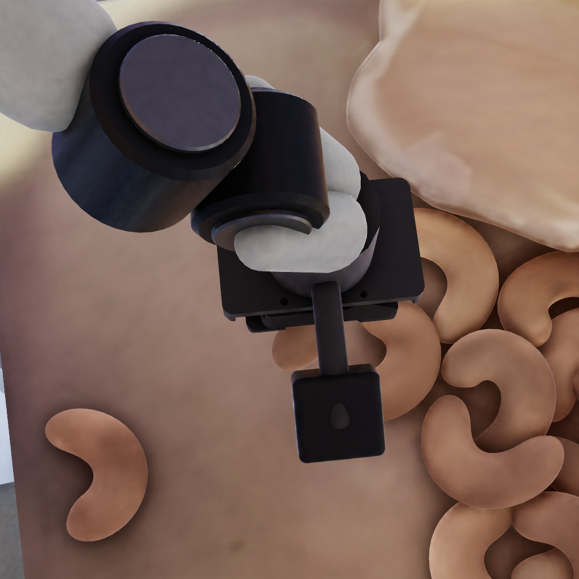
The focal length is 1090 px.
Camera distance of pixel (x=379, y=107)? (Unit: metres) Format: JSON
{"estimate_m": 0.688}

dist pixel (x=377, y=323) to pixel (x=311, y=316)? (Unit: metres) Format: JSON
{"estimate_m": 0.135}

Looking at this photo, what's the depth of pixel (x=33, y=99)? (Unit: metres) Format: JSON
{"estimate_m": 0.384}

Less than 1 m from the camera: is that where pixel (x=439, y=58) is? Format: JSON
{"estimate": true}

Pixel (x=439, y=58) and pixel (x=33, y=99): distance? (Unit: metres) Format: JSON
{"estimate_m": 0.374}

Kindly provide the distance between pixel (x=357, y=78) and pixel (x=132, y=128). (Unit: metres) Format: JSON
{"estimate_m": 0.345}

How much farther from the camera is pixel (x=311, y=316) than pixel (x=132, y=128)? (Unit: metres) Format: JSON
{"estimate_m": 0.185}

